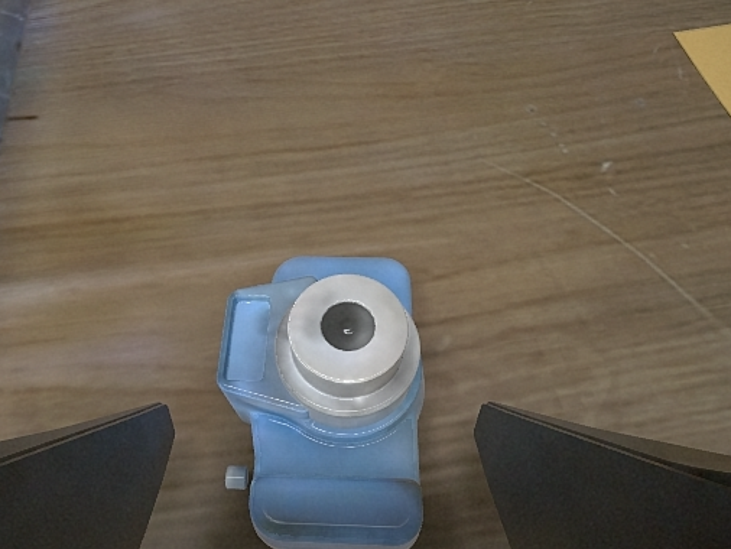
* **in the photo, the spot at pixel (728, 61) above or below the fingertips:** above
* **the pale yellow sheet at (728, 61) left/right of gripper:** right
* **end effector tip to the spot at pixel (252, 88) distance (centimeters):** 16
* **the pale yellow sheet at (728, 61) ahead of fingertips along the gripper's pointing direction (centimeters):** 16
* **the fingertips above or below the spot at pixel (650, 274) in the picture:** below
